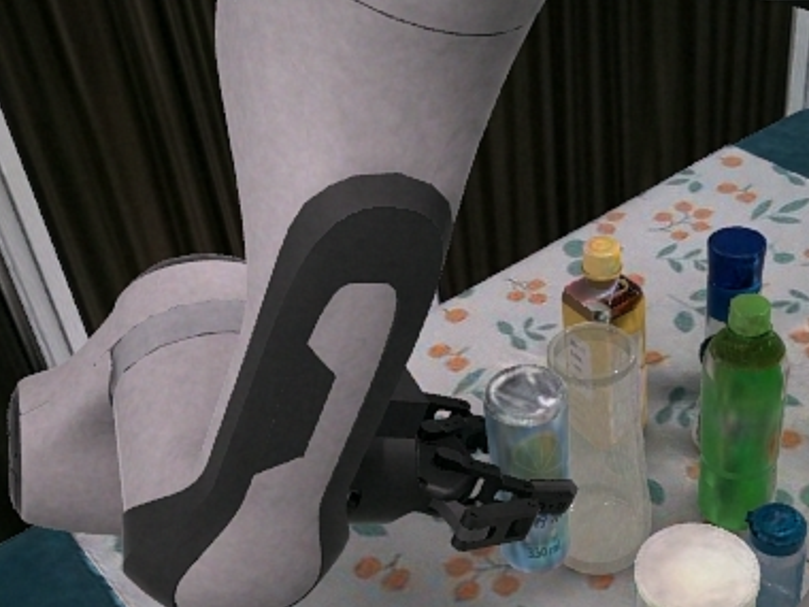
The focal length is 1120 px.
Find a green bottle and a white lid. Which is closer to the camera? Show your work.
Green bottle: at (735, 439), depth ≈ 84.0 cm
White lid: at (690, 556), depth ≈ 73.3 cm
Depths: 73.3 < 84.0
Closer to the camera: white lid
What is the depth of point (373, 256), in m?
0.38
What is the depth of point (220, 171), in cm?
131.9
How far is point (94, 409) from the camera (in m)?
0.54
